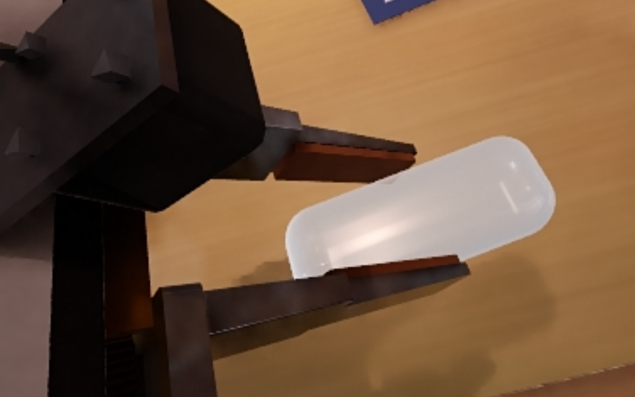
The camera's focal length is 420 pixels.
**Question:** Guess how far the spot at (335, 286) is from the lens. I need it in millimetres.
**Answer:** 91

**Question:** Report the depth value at the spot at (124, 193). I need it in millimetres.
**Answer:** 61

**Question:** what is distance of the spot at (137, 195) to the camera
I need it in millimetres.
**Answer:** 62

**Question:** Where along the depth axis is the spot at (174, 81), counting from the camera (millimetres)?
**Answer:** 43

